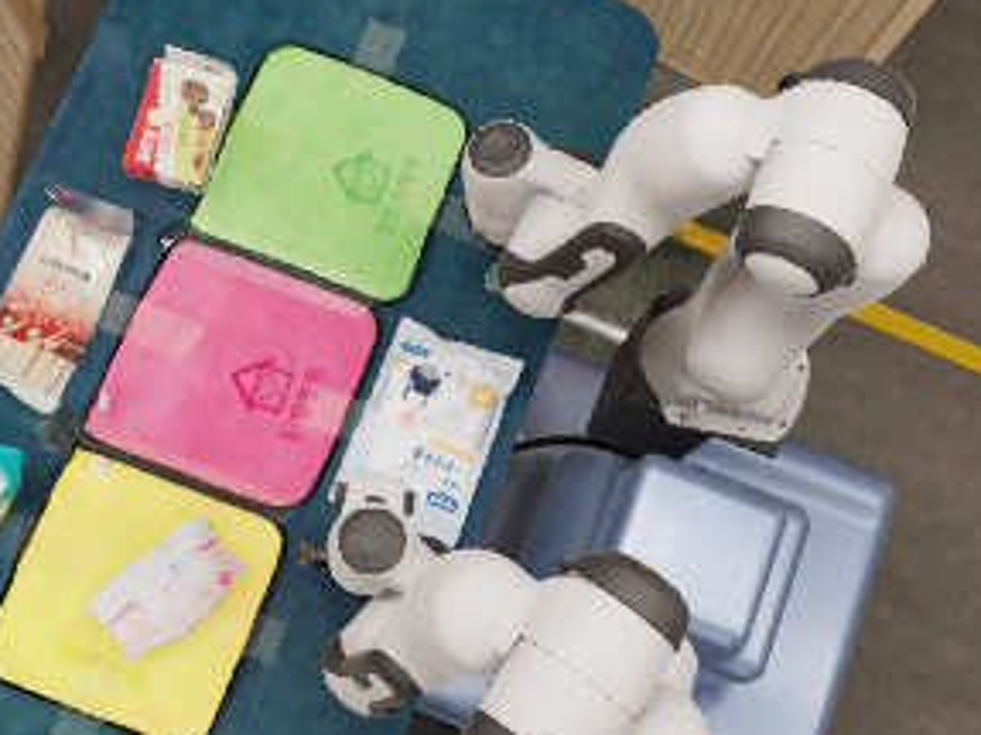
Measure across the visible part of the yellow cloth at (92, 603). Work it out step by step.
Actual size ≈ 29.5 cm
Endpoints: (10, 573), (241, 660)
Apparent size = √((241 - 10)² + (660 - 573)²) = 247 px
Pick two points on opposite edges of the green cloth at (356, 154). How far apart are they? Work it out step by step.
Actual size ≈ 30.4 cm
Endpoints: (233, 109), (451, 190)
Apparent size = √((451 - 233)² + (190 - 109)²) = 233 px
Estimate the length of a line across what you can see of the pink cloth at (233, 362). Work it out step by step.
Actual size ≈ 34.7 cm
Endpoints: (104, 311), (361, 412)
Apparent size = √((361 - 104)² + (412 - 311)²) = 276 px
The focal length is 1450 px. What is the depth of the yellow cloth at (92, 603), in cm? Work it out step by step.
Depth = focal length · actual size / apparent size = 1450 · 29.5 / 247 = 173.2 cm
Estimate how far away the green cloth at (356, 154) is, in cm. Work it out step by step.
Depth = focal length · actual size / apparent size = 1450 · 30.4 / 233 = 189.2 cm
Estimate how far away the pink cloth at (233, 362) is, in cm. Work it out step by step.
Depth = focal length · actual size / apparent size = 1450 · 34.7 / 276 = 182.3 cm
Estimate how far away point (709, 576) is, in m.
1.807
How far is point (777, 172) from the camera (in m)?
1.218
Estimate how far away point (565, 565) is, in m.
1.160
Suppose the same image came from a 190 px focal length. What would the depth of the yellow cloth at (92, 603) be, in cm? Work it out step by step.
Depth = focal length · actual size / apparent size = 190 · 29.5 / 247 = 22.7 cm
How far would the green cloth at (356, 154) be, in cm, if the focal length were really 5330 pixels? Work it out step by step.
Depth = focal length · actual size / apparent size = 5330 · 30.4 / 233 = 695.4 cm
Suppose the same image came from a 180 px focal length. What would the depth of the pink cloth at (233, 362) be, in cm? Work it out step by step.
Depth = focal length · actual size / apparent size = 180 · 34.7 / 276 = 22.6 cm
